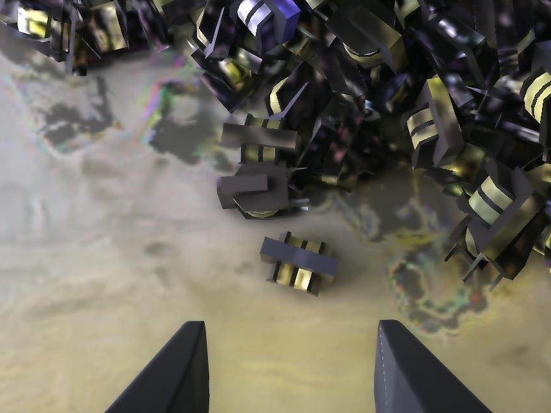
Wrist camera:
Estimate the distance between the camera and the coil seen at (286, 257). [inches] Reply in plain English.
Around 5.8 in.
Measure the surface at (294, 258) to the surface at (395, 80), straight line. [inches] Reply in plain English.
The distance is about 1.6 in.
Taking 10 in as the threshold, is the surface at (316, 2) beyond it from the camera? Answer yes or no.
No
Estimate how far the surface at (340, 185) lies from the coil seen at (286, 257) in the physical scene. [inches] Reply in plain English.
1.1 in
What's the depth to the surface at (340, 185), in inches? Reply in plain English.
The surface at (340, 185) sits about 6.6 in away.
What's the straight distance from the surface at (453, 119) over to the surface at (423, 98), in inches? Reply in plain English.
It's about 0.4 in.
